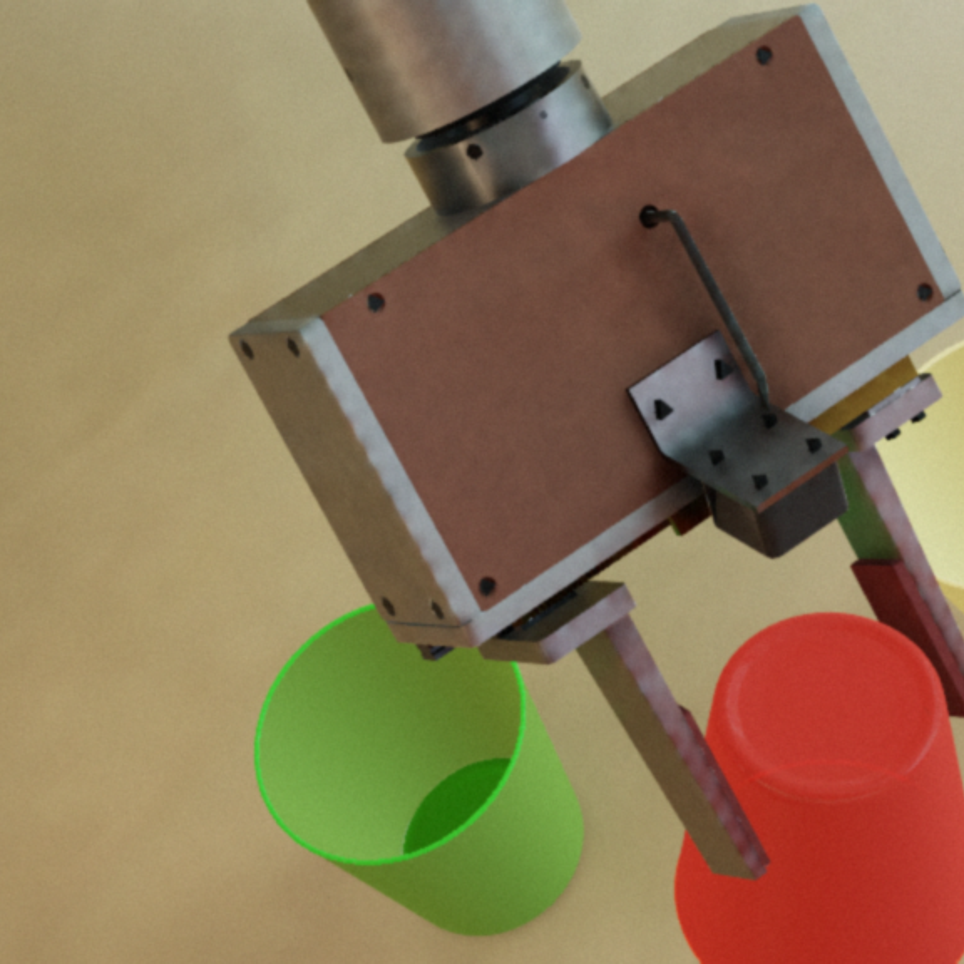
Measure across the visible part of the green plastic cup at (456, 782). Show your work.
Actual span ≈ 9.9 cm
Opposite edges: (276, 676), (580, 856)
Span in pixels = √((580 − 276)² + (856 − 676)²) = 353 px
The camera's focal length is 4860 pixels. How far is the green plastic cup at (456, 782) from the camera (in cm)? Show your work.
Distance = focal length × actual span ÷ span in pixels = 4860 × 9.9 ÷ 353 = 136.3 cm
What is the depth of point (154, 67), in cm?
150.7
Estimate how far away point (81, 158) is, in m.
1.501
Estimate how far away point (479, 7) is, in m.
1.082
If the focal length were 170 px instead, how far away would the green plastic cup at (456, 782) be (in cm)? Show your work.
Distance = focal length × actual span ÷ span in pixels = 170 × 9.9 ÷ 353 = 4.8 cm
